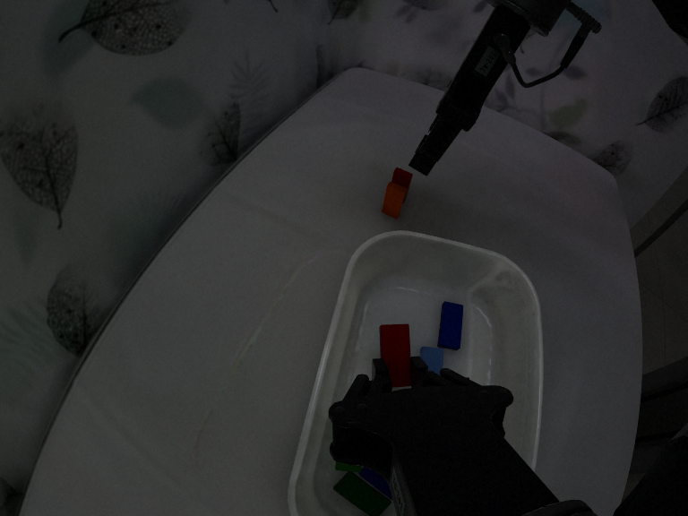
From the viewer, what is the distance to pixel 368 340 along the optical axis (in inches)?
9.86

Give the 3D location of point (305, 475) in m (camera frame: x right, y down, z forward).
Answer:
(-0.025, 0.140, 0.158)

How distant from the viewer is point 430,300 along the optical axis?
272mm

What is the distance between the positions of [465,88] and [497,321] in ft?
0.672

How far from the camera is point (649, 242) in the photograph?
615 mm

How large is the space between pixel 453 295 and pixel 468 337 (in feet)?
0.142

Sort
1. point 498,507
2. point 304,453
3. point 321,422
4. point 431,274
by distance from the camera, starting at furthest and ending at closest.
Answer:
point 431,274 → point 321,422 → point 304,453 → point 498,507

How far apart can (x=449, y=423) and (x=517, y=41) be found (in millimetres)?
220

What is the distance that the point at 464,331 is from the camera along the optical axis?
0.842ft

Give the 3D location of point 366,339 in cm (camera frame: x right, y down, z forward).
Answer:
(2.0, 6.9, 25.1)

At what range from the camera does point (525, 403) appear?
7.08 inches

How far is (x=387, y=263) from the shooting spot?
0.860 feet

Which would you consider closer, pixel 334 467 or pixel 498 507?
pixel 498 507

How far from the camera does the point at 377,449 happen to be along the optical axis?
0.389 ft

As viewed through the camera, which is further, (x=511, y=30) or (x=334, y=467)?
(x=334, y=467)

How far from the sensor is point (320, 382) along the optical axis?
0.575ft

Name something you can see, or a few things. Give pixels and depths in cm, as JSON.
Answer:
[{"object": "green domino", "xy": [363, 499], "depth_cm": 17.4}, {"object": "red domino", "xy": [399, 352], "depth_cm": 19.0}, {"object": "orange domino", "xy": [395, 203], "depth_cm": 30.7}, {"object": "dark blue domino", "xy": [450, 309], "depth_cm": 25.9}]

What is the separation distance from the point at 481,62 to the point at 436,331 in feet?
0.722
